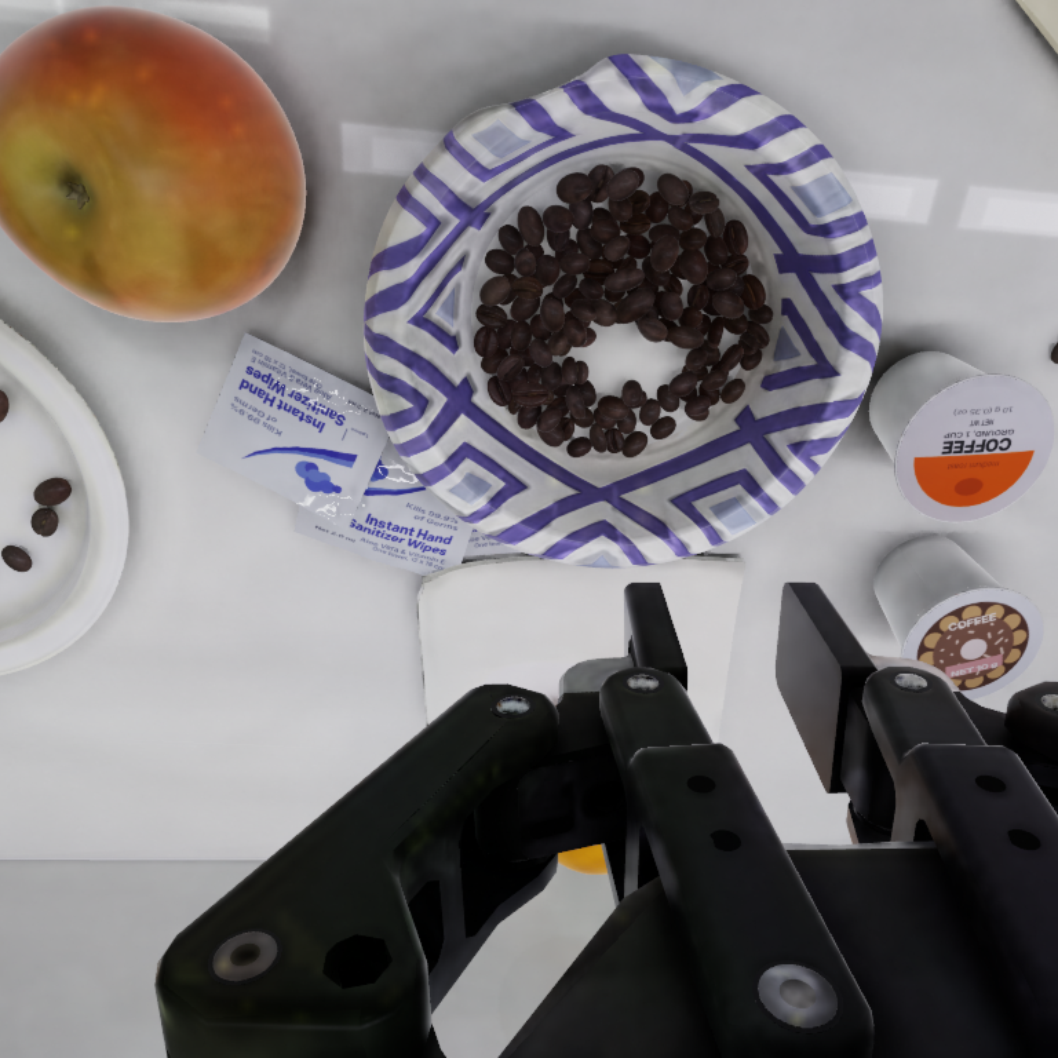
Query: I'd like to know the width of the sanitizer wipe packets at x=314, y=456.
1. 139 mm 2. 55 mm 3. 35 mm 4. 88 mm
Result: 2
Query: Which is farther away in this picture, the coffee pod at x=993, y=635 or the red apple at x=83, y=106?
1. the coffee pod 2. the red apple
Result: 1
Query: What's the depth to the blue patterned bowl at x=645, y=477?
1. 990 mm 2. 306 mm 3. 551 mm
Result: 2
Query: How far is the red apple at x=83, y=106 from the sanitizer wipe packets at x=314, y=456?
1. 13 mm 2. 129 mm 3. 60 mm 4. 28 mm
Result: 2
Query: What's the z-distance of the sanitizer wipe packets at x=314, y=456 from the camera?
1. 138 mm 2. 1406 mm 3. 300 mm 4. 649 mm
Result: 3
